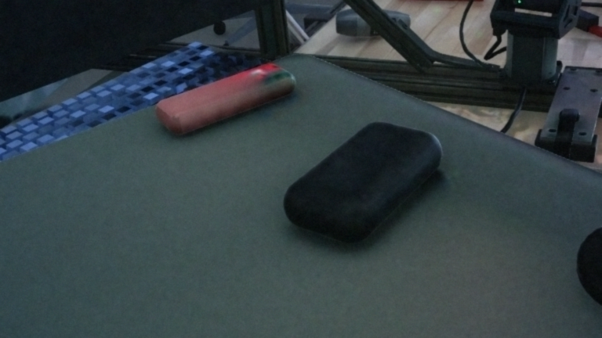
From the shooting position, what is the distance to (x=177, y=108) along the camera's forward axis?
575 millimetres

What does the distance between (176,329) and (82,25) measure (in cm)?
18.1

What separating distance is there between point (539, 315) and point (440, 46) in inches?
28.82

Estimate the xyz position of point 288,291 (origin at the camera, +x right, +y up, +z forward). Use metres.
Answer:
(-0.007, -0.069, 0.402)

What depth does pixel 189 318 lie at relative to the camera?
392 mm

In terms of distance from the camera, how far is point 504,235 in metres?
0.424

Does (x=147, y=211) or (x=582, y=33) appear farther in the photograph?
(x=582, y=33)

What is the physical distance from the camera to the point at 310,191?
1.413 feet

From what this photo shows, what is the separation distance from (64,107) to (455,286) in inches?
22.11

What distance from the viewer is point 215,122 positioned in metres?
0.596

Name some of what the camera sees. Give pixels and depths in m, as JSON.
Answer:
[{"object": "pink case", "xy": [174, 116], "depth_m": 0.569}]

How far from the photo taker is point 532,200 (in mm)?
451

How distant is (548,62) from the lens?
827mm

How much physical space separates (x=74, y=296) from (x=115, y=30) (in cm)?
19.7

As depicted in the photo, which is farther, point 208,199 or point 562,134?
point 562,134

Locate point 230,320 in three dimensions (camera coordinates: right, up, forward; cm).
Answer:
(-3.8, -8.2, 38.7)

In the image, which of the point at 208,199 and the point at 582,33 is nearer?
the point at 208,199

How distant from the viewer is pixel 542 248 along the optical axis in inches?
16.15
